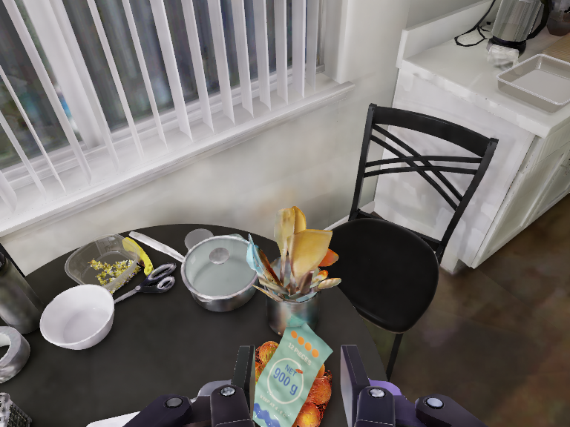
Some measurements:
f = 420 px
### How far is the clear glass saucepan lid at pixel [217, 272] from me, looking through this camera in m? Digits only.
1.02

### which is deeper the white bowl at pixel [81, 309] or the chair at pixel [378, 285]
chair

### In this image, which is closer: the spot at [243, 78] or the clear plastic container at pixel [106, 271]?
clear plastic container at pixel [106, 271]

